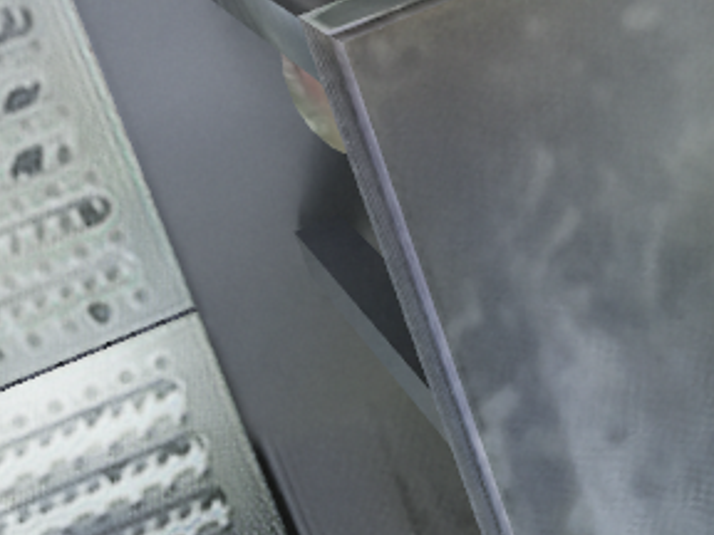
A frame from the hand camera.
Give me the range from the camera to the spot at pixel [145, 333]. 134 centimetres
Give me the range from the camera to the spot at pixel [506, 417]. 55 centimetres
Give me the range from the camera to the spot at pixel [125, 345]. 134 centimetres
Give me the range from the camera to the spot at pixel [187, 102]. 131 centimetres
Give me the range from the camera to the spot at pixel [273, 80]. 132 centimetres
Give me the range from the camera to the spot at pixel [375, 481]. 142 centimetres
